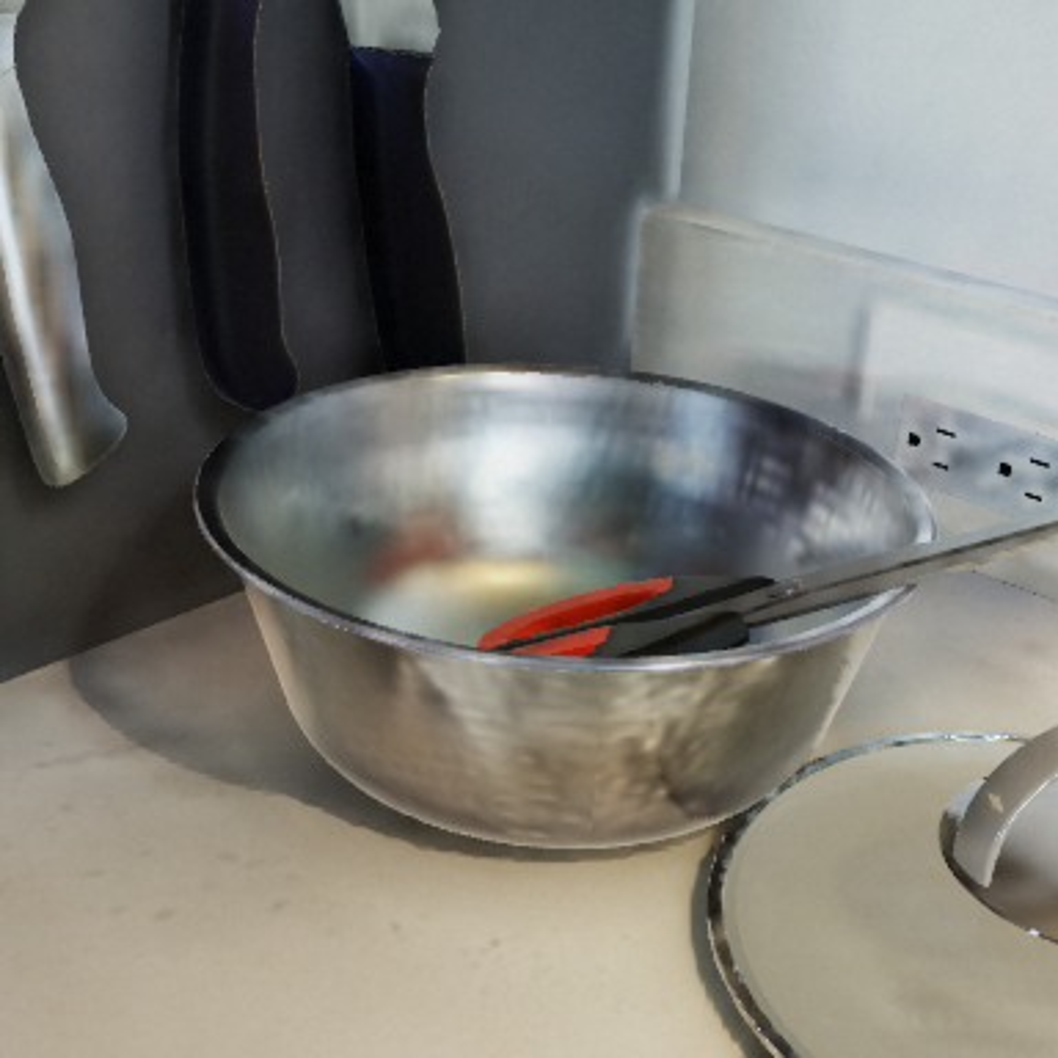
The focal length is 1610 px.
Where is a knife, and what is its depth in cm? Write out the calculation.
Location: (252, 378)
Endpoints: (182, 210), (269, 202)
Span in the image = sqrt((269 - 182)^2 + (210 - 202)^2) = 87 px
Real span: about 2.4 cm
Distance from the camera = focal length * real span / span in the image = 1610 * 2.4 / 87 = 44.4 cm
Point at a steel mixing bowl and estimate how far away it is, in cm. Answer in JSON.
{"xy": [450, 522], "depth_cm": 51.4}
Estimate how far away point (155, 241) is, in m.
0.456
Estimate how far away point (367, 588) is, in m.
0.495
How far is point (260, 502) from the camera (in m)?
0.448
